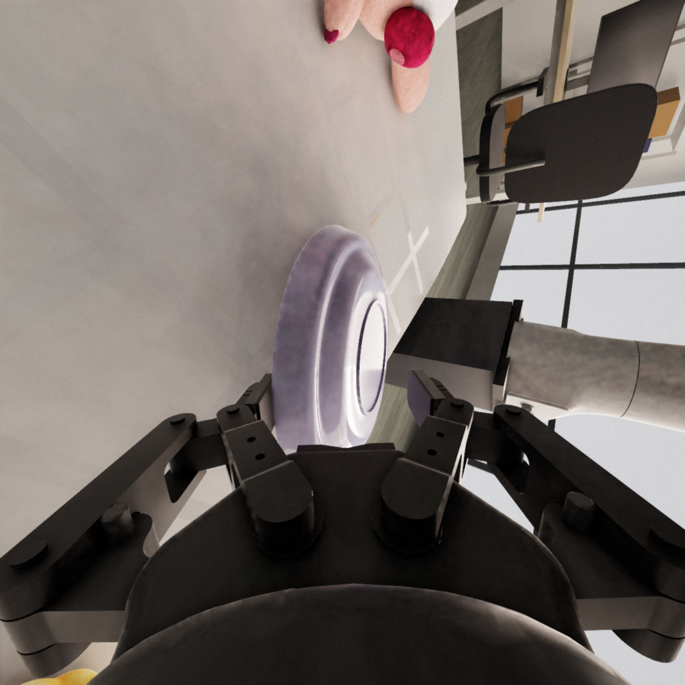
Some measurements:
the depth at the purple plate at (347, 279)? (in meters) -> 0.154 m
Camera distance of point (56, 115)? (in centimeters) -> 9.7 cm
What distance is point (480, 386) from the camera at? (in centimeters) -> 42.9 cm
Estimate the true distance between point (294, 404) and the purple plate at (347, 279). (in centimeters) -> 7.7 cm
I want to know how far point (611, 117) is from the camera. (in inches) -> 46.2 in
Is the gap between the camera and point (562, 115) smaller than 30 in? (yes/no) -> No
